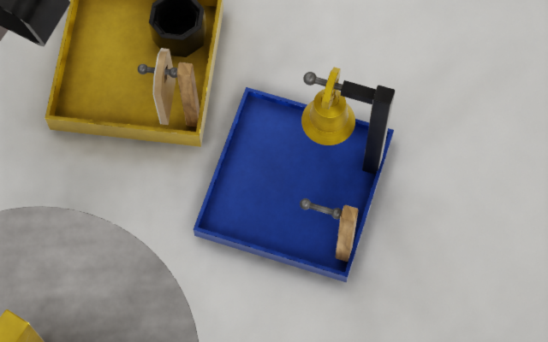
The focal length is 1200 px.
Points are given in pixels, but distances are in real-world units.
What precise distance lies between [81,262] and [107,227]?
2.3 cm

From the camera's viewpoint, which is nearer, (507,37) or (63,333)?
(63,333)

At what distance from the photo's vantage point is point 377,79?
0.927 m

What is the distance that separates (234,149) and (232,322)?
0.131 meters

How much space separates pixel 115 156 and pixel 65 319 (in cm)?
28.7

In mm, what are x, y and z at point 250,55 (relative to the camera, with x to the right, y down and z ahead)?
(-18, -90, 936)

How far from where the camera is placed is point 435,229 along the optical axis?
881 mm

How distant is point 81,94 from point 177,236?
13.5 centimetres

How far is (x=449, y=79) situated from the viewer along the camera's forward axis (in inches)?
36.47

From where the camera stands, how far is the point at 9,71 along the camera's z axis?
3.059 ft

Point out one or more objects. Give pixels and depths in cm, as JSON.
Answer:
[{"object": "blue tray", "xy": [247, 194], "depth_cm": 88.3}, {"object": "bell", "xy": [324, 110], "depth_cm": 81.0}]

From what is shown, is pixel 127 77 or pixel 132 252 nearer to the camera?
pixel 132 252

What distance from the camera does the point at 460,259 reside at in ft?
2.860

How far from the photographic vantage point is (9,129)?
35.98 inches

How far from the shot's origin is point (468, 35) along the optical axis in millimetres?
940

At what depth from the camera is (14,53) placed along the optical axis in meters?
0.938

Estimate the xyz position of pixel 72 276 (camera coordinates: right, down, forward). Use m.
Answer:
(-0.107, 0.056, 0.640)
